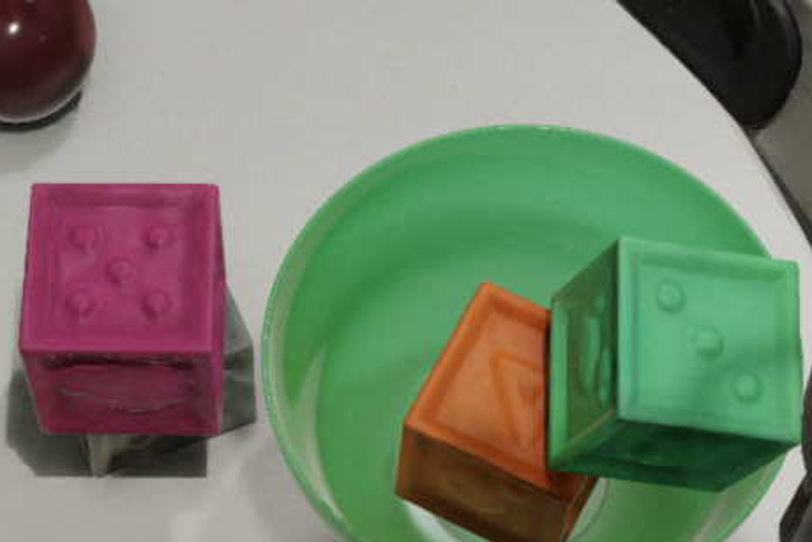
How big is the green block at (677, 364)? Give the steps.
True span ≈ 7.5 cm
Endpoints: (548, 364), (801, 364)
Span in pixels = 801 - 548 = 253 px
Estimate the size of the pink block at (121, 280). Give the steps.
True span ≈ 7.4 cm
Endpoints: (121, 183), (121, 433)
Span in pixels = 433 - 183 = 250 px
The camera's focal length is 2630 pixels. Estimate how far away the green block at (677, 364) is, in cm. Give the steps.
Distance from the camera = focal length · true span / span in pixels = 2630 · 7.5 / 253 = 78.0 cm
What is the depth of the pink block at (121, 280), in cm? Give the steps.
Distance from the camera = focal length · true span / span in pixels = 2630 · 7.4 / 250 = 77.8 cm
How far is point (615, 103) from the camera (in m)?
0.875
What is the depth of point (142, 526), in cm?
81.2
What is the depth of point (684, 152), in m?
0.865
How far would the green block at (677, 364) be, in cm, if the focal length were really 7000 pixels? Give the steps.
Distance from the camera = focal length · true span / span in pixels = 7000 · 7.5 / 253 = 207.5 cm
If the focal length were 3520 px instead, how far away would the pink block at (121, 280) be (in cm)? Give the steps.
Distance from the camera = focal length · true span / span in pixels = 3520 · 7.4 / 250 = 104.2 cm
